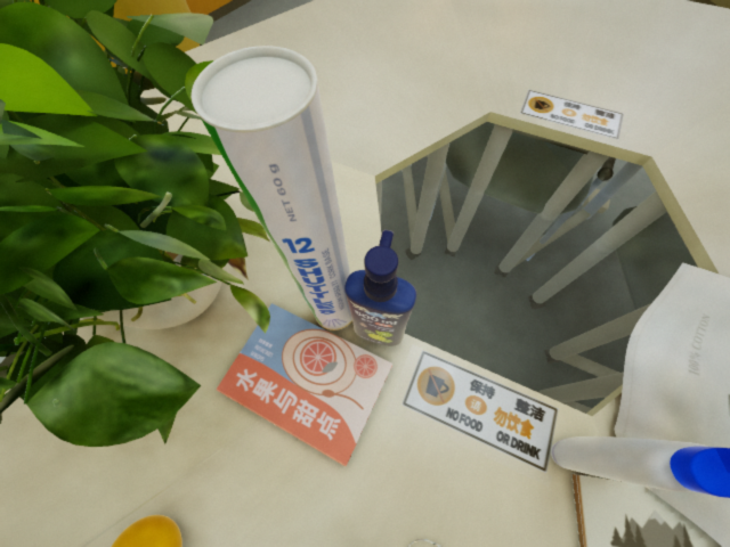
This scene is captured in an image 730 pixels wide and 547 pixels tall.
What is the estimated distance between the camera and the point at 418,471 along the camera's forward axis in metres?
0.43

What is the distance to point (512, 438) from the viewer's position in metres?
0.44

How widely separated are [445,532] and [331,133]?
2.300 feet

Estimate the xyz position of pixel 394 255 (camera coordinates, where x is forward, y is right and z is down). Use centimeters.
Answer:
(29.7, 2.6, -1.6)

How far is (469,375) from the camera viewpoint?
0.48 meters

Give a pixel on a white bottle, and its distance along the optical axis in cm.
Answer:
(640, 459), 28.9 cm

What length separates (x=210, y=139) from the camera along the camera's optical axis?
13.79 inches

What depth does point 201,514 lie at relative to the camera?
1.374ft

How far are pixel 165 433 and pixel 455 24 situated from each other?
1045 mm

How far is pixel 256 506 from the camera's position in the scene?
421mm

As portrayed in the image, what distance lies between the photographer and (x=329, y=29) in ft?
2.80

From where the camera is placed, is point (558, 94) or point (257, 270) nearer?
point (257, 270)

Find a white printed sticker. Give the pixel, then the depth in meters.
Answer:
(508, 408), 0.460 meters

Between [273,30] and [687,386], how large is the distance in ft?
3.69

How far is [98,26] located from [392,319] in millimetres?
387

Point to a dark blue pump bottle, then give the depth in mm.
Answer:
[387, 315], 362 mm

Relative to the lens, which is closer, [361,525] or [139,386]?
[139,386]

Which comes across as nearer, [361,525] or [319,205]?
[319,205]

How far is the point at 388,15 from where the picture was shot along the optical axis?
0.87 meters

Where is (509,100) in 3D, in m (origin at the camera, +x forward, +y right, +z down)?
(0.721, 0.317, -0.380)
